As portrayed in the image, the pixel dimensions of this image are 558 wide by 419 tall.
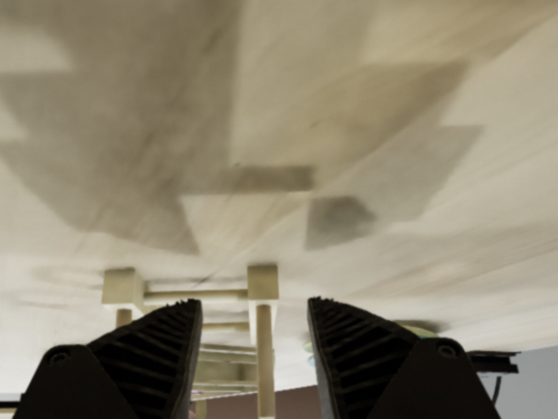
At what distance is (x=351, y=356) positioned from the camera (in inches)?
6.33

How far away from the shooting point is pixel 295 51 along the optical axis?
10.0 centimetres

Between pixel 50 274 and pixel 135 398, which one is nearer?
pixel 135 398

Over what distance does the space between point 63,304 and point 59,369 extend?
0.514 feet

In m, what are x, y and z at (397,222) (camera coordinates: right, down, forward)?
(0.046, 0.005, 0.188)

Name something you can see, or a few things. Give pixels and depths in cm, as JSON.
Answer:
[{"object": "wooden dish rack", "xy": [128, 288], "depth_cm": 22.1}]

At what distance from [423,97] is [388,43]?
2.2 cm

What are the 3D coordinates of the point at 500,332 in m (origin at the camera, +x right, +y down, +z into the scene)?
(0.197, 0.109, 0.438)

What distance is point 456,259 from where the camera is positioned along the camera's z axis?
0.23m

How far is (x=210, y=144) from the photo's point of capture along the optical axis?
13.0 cm

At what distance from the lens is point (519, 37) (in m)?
0.10

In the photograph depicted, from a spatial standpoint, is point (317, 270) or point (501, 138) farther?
point (317, 270)

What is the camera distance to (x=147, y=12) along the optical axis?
0.09m

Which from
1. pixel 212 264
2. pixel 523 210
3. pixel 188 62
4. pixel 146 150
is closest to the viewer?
pixel 188 62

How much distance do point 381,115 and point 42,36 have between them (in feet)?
0.26

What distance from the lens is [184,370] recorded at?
0.16 m

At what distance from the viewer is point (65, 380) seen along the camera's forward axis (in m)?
0.14

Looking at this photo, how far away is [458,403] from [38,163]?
5.22 inches
